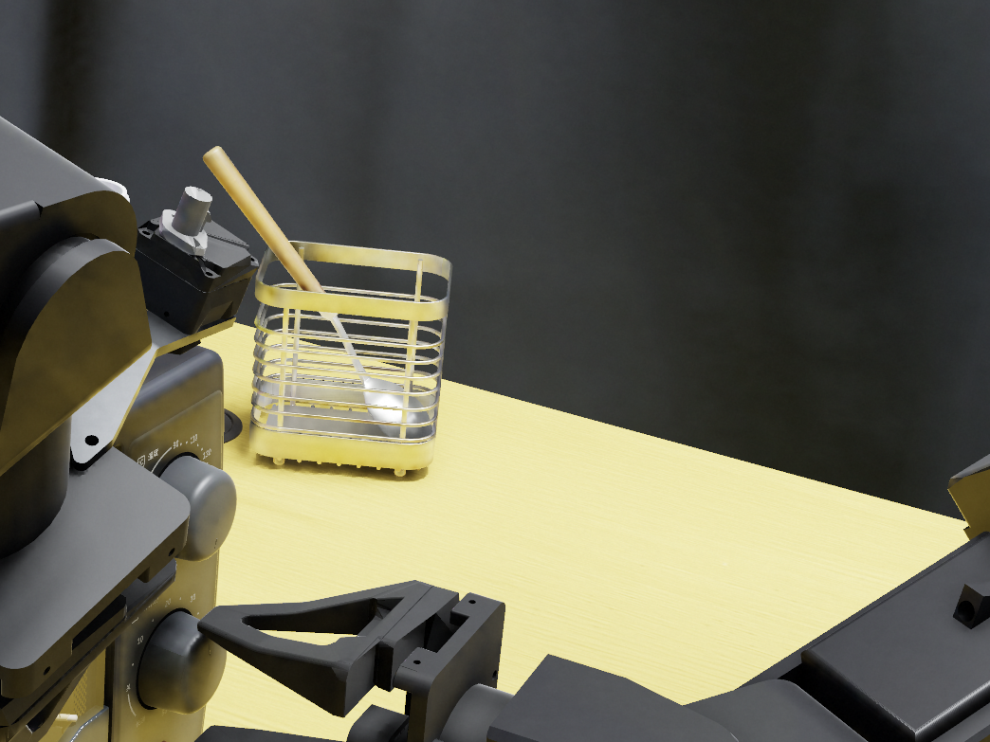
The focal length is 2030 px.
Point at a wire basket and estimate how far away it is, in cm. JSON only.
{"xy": [351, 427], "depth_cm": 112.0}
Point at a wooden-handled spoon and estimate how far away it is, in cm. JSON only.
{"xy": [218, 169], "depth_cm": 107.4}
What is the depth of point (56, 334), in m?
0.413
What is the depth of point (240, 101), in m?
1.604
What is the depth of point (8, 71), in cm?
149.5
